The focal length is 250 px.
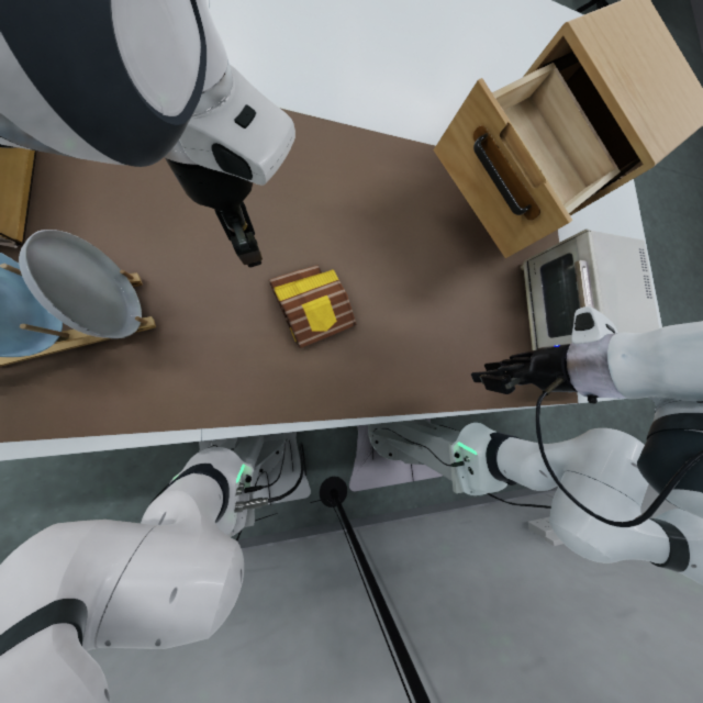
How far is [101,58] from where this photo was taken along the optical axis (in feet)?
0.311

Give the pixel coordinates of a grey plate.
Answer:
(90, 280)

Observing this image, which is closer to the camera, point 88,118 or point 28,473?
point 88,118

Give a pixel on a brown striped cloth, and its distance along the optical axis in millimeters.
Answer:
(302, 304), 579 millimeters

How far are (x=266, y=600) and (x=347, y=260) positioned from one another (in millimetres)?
1147

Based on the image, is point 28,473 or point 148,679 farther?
point 28,473

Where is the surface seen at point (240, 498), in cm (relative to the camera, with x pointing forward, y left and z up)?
(62.9, 28.3, -37.2)

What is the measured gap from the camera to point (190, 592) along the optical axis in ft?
0.922

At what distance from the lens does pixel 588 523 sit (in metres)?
0.440

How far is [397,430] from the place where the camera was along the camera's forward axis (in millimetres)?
1244

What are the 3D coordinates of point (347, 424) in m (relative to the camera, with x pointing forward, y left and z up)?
(0.614, 0.010, -0.181)

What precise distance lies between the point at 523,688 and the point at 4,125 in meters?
1.162

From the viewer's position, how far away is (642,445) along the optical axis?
47.2cm

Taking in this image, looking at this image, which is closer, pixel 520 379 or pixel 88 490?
pixel 520 379

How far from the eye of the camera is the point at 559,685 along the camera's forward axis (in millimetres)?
591

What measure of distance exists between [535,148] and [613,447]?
2.230 feet

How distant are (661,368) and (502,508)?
1.507 metres

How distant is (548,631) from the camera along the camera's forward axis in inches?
28.30

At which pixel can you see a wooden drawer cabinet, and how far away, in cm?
(542,158), 59.1 cm

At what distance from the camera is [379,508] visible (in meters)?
1.356
